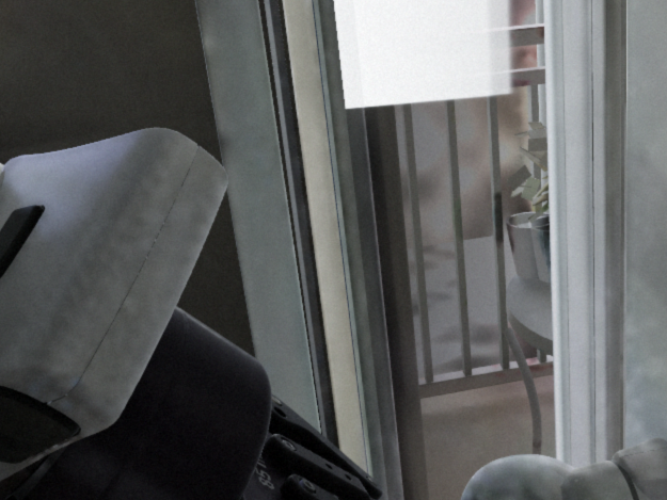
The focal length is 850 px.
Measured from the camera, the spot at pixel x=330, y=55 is 981 millimetres away.
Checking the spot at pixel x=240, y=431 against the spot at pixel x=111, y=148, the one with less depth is the spot at pixel x=111, y=148.
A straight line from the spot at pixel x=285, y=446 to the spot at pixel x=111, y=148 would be 123 millimetres long.
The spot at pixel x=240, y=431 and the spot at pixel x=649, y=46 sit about 142 millimetres from each other.
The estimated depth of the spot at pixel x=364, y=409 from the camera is 1150 millimetres.
